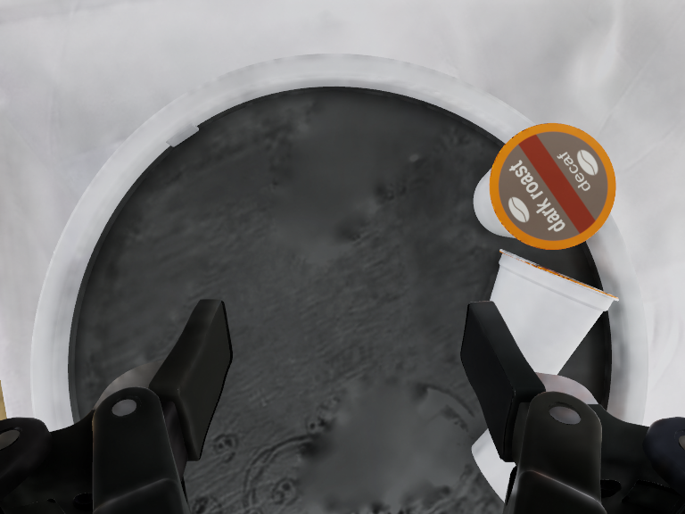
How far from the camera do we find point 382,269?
202mm

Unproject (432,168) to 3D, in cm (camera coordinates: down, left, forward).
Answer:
(-4.5, -4.5, 20.3)

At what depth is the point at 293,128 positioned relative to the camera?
0.665ft

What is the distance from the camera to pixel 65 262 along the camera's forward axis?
191mm

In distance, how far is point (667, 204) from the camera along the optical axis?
0.377m

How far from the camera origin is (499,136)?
198 millimetres

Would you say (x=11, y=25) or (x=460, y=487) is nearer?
(x=460, y=487)

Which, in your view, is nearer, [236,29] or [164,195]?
[164,195]

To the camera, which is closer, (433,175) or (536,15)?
(433,175)

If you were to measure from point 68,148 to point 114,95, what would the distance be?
6.6 centimetres

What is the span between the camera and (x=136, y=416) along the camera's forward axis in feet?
0.239

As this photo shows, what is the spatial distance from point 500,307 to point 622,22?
0.370 meters

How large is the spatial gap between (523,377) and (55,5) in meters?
0.491

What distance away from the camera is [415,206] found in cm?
20.2

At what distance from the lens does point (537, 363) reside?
0.166 metres

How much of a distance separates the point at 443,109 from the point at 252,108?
0.314 feet

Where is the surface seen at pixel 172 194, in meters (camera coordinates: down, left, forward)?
(-0.031, 0.086, 0.203)
